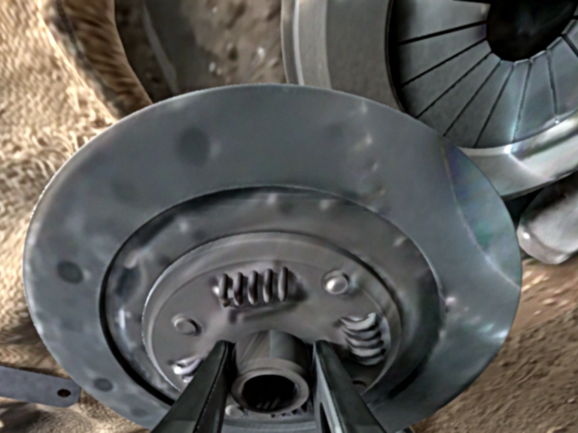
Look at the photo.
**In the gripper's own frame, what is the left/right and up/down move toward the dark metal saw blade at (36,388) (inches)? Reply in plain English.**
Move 7.3 in left and 4.6 in down.

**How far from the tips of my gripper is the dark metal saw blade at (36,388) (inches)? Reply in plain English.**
About 8.9 in from the dark metal saw blade.

